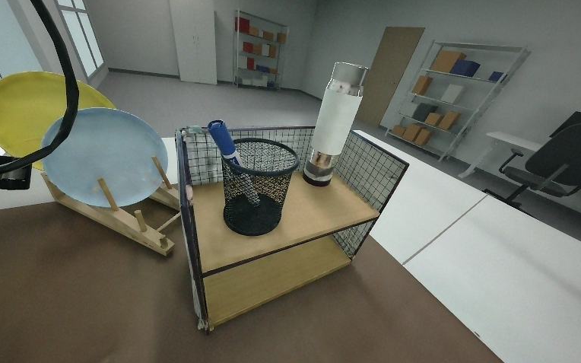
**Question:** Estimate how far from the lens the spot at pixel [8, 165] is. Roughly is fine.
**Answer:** About 4 in

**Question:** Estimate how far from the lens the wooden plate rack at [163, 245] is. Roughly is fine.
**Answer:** About 13 in

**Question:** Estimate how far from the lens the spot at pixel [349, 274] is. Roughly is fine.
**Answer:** About 15 in

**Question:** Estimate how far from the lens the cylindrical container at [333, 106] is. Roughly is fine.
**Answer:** About 11 in

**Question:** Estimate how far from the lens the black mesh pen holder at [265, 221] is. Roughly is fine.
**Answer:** About 9 in

